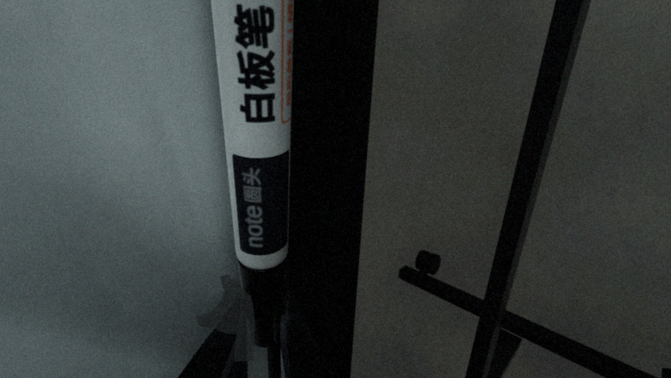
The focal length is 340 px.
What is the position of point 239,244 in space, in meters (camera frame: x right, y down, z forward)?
(-0.025, 0.015, 0.087)

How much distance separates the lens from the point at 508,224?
41.8 centimetres

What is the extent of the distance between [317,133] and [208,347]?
0.205 ft

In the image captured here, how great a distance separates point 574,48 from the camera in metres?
0.358

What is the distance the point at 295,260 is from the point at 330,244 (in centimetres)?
2.6

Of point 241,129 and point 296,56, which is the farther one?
point 296,56

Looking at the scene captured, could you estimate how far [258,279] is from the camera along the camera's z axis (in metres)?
0.092

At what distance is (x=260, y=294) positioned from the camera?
3.78 inches

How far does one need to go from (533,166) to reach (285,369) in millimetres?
388

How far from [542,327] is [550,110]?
0.491 metres

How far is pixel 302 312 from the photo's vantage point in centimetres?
12.9

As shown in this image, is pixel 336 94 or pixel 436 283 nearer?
pixel 336 94

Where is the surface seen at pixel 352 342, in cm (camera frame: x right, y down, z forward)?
(0.5, 4.8, 10.5)

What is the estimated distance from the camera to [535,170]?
1.264ft

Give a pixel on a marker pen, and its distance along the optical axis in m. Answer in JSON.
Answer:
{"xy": [255, 197], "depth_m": 0.078}

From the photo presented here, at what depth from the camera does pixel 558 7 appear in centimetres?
33.8

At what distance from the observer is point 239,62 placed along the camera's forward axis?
0.063m

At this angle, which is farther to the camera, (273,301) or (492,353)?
(492,353)
